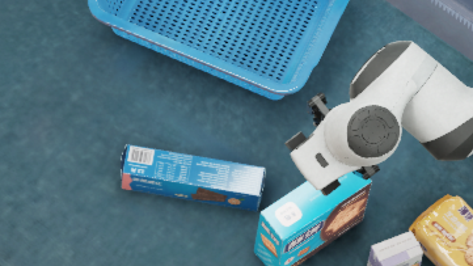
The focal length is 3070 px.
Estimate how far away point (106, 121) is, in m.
4.560
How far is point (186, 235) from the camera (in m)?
4.474
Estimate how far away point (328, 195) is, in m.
4.359
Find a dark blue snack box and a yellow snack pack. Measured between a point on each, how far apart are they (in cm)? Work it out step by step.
Dark blue snack box: at (219, 191), depth ≈ 446.0 cm
Yellow snack pack: at (450, 222), depth ≈ 444.0 cm
Offset in the image plane ≈ 33.6 cm
Depth offset = 446.0 - 444.0 = 2.0 cm
Total distance = sqrt(offset in the image plane^2 + depth offset^2) = sqrt(33.6^2 + 2.0^2) = 33.7 cm
